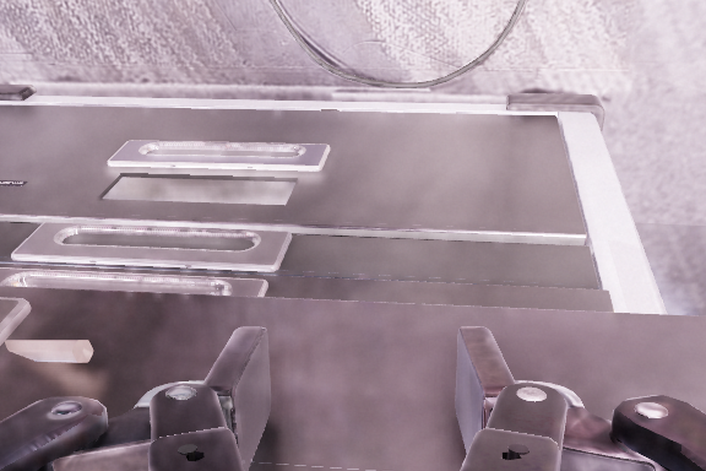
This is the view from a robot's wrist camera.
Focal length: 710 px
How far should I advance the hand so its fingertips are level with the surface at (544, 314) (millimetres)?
33 mm
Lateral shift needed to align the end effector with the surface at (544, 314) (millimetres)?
51 mm to the right
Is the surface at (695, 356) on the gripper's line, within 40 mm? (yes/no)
No
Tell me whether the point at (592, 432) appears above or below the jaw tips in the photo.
Below
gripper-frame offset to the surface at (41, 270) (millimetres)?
227 mm to the left, 57 mm down, 317 mm forward
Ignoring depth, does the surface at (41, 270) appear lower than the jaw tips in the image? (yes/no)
No
